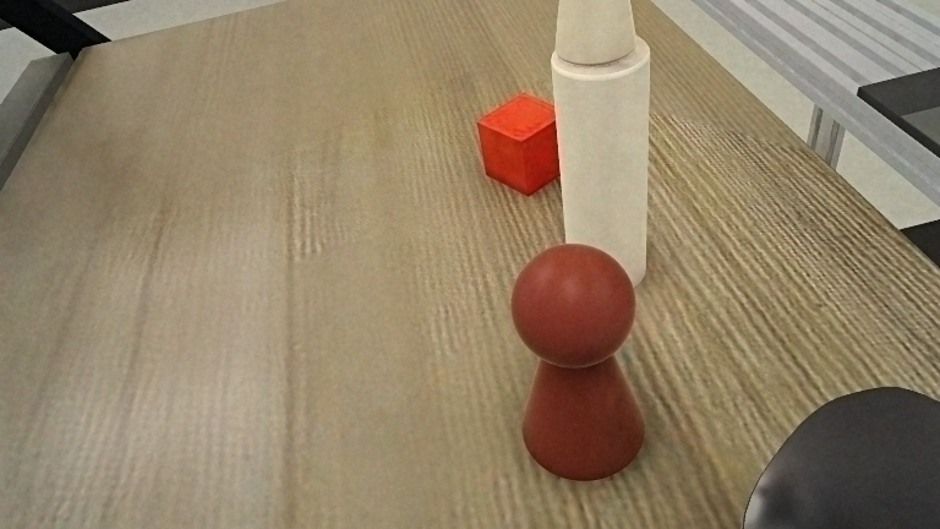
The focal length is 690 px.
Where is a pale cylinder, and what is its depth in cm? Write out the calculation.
Position in the image: (584, 132)
Edge pixels: (559, 161), (647, 161)
Apparent size = 647 - 559 = 88 px
Actual size ≈ 2.8 cm
Depth = focal length · actual size / apparent size = 690 · 2.8 / 88 = 22.0 cm
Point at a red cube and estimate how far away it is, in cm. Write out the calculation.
Position in the image: (530, 162)
Edge pixels: (514, 97), (522, 194)
Apparent size = √((522 - 514)² + (194 - 97)²) = 97 px
Actual size ≈ 4.5 cm
Depth = focal length · actual size / apparent size = 690 · 4.5 / 97 = 32.0 cm
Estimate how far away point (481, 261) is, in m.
0.28
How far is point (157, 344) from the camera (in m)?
0.28
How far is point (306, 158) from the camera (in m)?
0.36
